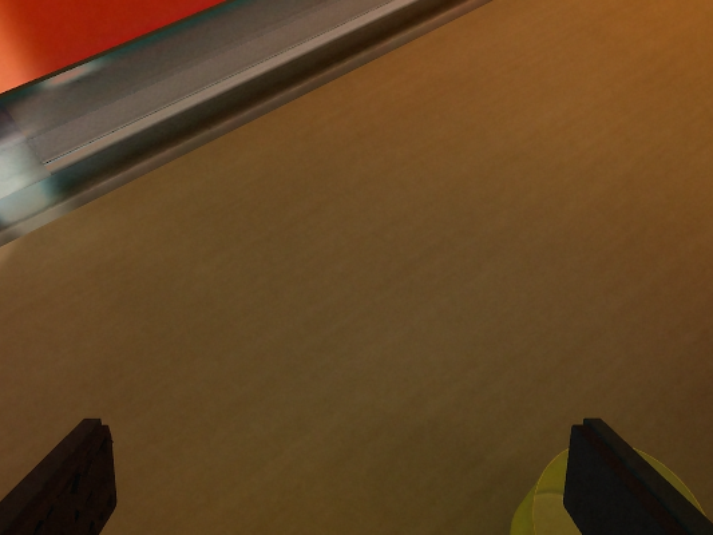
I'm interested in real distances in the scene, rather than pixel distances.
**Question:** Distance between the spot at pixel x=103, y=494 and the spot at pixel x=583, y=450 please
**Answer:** Roughly 9.6 cm in a straight line.

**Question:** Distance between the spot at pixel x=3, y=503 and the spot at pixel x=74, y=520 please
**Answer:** Roughly 1.4 cm in a straight line.

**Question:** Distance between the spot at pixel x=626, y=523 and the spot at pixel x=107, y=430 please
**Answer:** Roughly 9.8 cm in a straight line.

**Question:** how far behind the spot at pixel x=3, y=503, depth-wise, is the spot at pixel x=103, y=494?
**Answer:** Roughly 2.3 cm.

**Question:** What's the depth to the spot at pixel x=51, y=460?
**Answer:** About 9.0 cm.

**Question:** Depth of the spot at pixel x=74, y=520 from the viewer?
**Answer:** Depth: 8.9 cm.

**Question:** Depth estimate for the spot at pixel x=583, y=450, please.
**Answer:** Looks like 10.3 cm.

